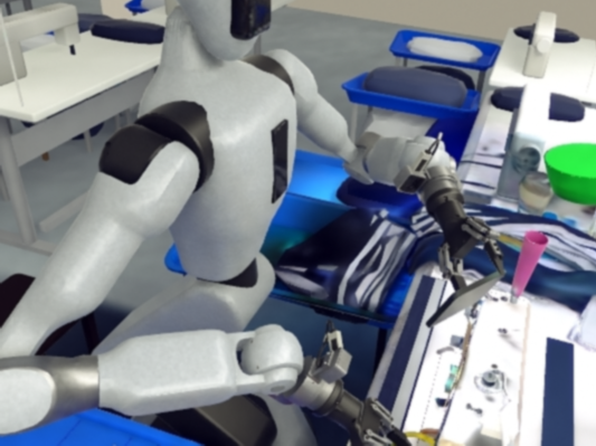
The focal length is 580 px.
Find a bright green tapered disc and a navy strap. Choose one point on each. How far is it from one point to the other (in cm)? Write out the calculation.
Bright green tapered disc: pixel (593, 167), depth ≈ 149.9 cm
Navy strap: pixel (555, 408), depth ≈ 113.2 cm
Difference across the image ≈ 55.2 cm
Depth difference = 149.9 − 113.2 = 36.7 cm
Straight-line distance = √(difference across the image² + depth difference²) = √(55.2² + 36.7²) = 66.3 cm
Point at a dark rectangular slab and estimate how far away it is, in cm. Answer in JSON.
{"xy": [467, 296], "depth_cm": 83.2}
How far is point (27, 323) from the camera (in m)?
0.75
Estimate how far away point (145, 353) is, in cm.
80.2
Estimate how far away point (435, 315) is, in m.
0.80
